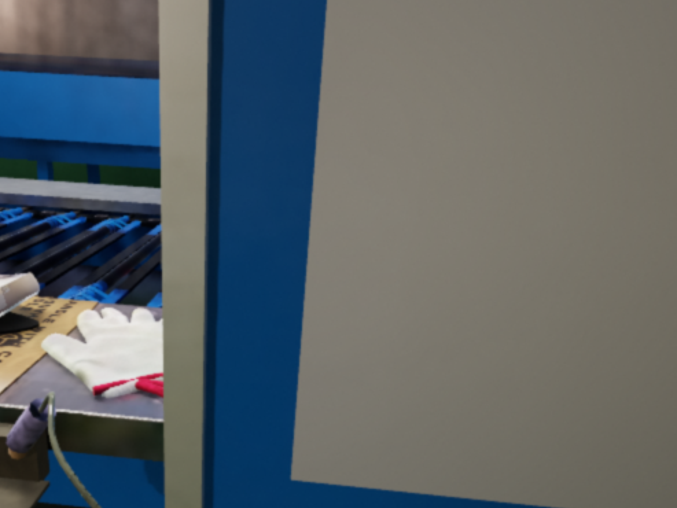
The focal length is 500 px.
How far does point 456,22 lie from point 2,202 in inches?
53.45

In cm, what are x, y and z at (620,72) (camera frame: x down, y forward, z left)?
(-9.7, 28.9, -14.7)

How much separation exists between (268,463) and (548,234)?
24.6 centimetres

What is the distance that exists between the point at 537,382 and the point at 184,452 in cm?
24.5

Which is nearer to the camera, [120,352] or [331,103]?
[331,103]

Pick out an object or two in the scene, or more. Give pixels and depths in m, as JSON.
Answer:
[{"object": "white work glove", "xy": [107, 364], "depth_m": 0.465}, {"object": "thin flexible tube", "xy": [96, 505], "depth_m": 0.315}]

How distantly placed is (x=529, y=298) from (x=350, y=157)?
140 millimetres

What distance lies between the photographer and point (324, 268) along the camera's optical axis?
1.027 feet

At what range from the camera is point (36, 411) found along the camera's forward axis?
0.366m

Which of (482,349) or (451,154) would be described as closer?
(451,154)

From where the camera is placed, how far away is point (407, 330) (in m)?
0.326

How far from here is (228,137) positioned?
301 mm

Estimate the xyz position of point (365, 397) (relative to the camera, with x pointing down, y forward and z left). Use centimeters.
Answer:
(9.6, 33.9, -1.7)

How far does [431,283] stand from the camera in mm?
318

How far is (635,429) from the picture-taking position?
1.150ft

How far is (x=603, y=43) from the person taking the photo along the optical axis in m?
0.284

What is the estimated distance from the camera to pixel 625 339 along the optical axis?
33.3 cm

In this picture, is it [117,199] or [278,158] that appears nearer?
[278,158]
